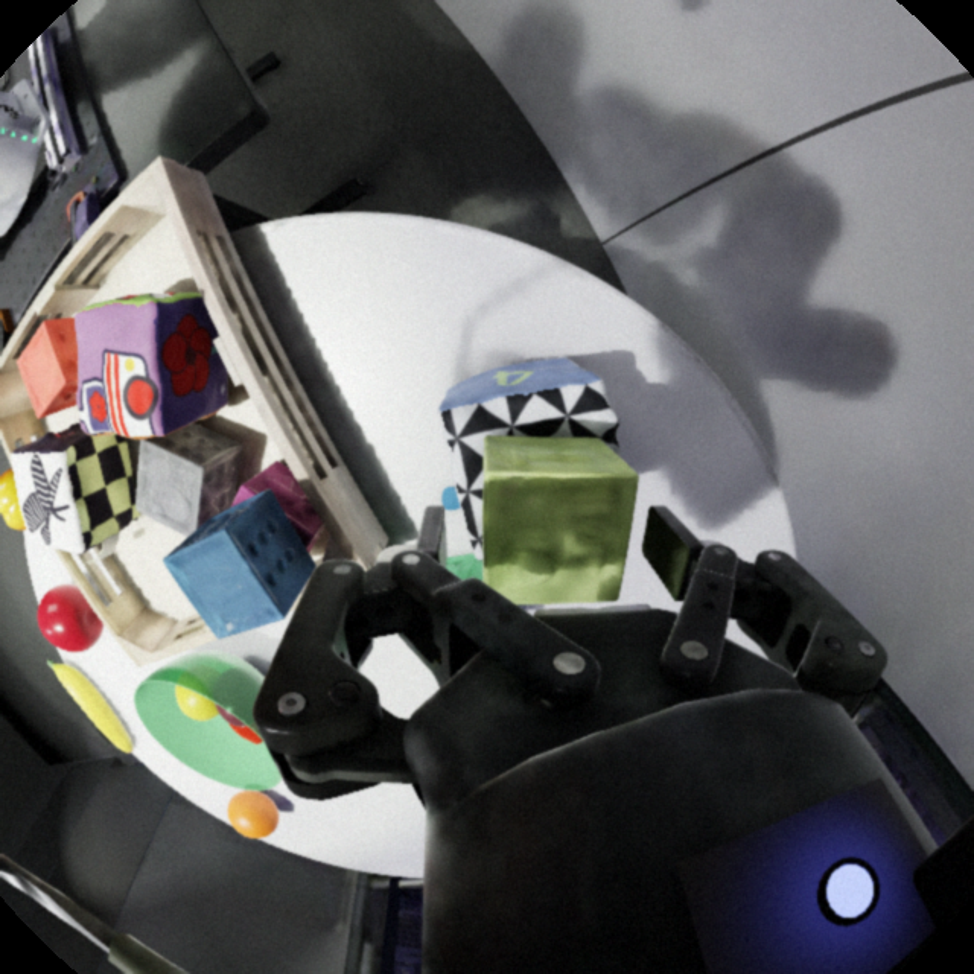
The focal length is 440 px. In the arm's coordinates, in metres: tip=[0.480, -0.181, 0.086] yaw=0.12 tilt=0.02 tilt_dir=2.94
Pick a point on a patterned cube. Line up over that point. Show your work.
Patterned cube: at (547, 396)
Spot straight below the gripper: (536, 492)
Gap right in the image ≈ 0.001 m
Gap up in the image ≈ 0.045 m
Image right, in the arm's axes = (cos(yaw), sin(yaw)) = (cos(0.12), sin(0.12)) = (0.993, 0.120)
Image up, in the arm's axes = (-sin(yaw), cos(yaw)) = (-0.120, 0.993)
Move = gap right * image right + gap up * image up = 0.001 * (0.993, 0.120) + 0.045 * (-0.120, 0.993) = (-0.004, 0.045) m
Goal = tip + move = (0.480, -0.181) + (-0.004, 0.045) = (0.476, -0.136) m
Length of the move = sqrt((-0.004)^2 + 0.045^2) = 0.045 m
Lined up before moving (within 0.02 m)? 0.045 >= 0.02, so no
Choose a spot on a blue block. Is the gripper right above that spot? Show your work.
Blue block: at (248, 548)
Spot straight below the gripper: (536, 492)
Gap right in the image ≈ -0.140 m
Gap up in the image ≈ -0.025 m
Image right, in the arm's axes = (cos(yaw), sin(yaw)) = (cos(0.12), sin(0.12)) = (0.993, 0.120)
Image up, in the arm's axes = (-sin(yaw), cos(yaw)) = (-0.120, 0.993)
Move = gap right * image right + gap up * image up = -0.140 * (0.993, 0.120) + (-0.025) * (-0.120, 0.993) = (-0.136, -0.042) m
Goal = tip + move = (0.480, -0.181) + (-0.136, -0.042) = (0.344, -0.223) m
Length of the move = sqrt((-0.136)^2 + (-0.042)^2) = 0.142 m
Lined up (within 0.02 m)? 0.142 >= 0.02, so no
